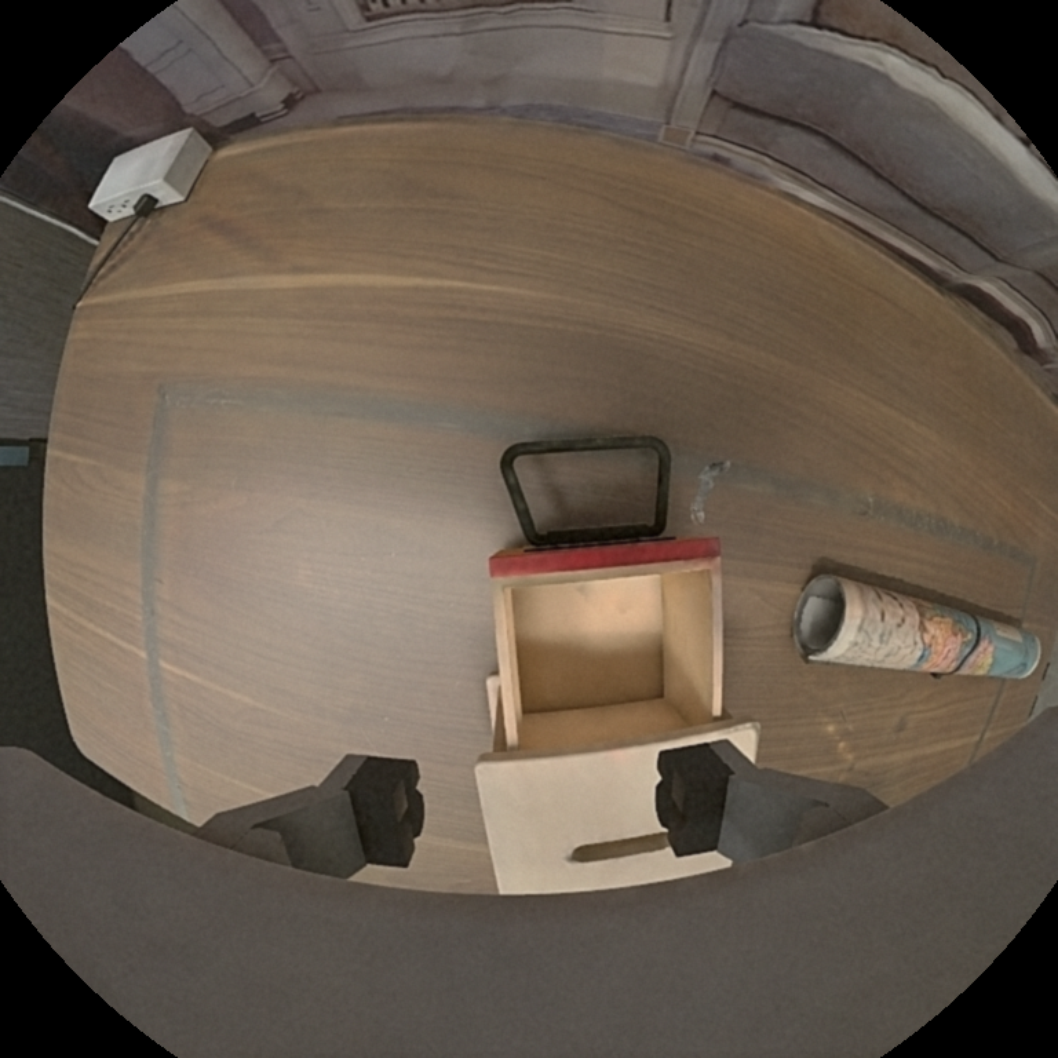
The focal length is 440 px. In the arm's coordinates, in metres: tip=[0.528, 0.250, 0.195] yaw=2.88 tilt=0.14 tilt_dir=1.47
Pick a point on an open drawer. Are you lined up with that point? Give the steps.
Open drawer: pixel (657, 641)
Where the gripper would land: (524, 578)
Offset right in the image ~ 0.091 m
Offset up in the image ~ -0.049 m
Image right, in the arm's axes = (cos(yaw), sin(yaw)) = (cos(2.88), sin(2.88)) = (-0.966, 0.259)
Image up, in the arm's axes = (-sin(yaw), cos(yaw)) = (-0.259, -0.966)
Move = offset right * image right + offset up * image up = 0.091 * (-0.966, 0.259) + (-0.049) * (-0.259, -0.966) = (-0.075, 0.071) m
Goal = tip + move = (0.528, 0.250) + (-0.075, 0.071) = (0.453, 0.321) m
Distance to move = sqrt((-0.075)**2 + 0.071**2) = 0.103 m
Lined up (within 0.02 m)? 0.103 >= 0.02, so no
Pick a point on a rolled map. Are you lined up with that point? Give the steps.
Rolled map: pixel (927, 633)
Where the gripper would land: (524, 578)
Offset right in the image ~ 0.326 m
Offset up in the image ~ -0.063 m
Image right, in the arm's axes = (cos(yaw), sin(yaw)) = (cos(2.88), sin(2.88)) = (-0.966, 0.259)
Image up, in the arm's axes = (-sin(yaw), cos(yaw)) = (-0.259, -0.966)
Move = offset right * image right + offset up * image up = 0.326 * (-0.966, 0.259) + (-0.063) * (-0.259, -0.966) = (-0.299, 0.145) m
Goal = tip + move = (0.528, 0.250) + (-0.299, 0.145) = (0.229, 0.395) m
Distance to move = sqrt((-0.299)**2 + 0.145**2) = 0.332 m
Lined up (within 0.02 m)? 0.332 >= 0.02, so no
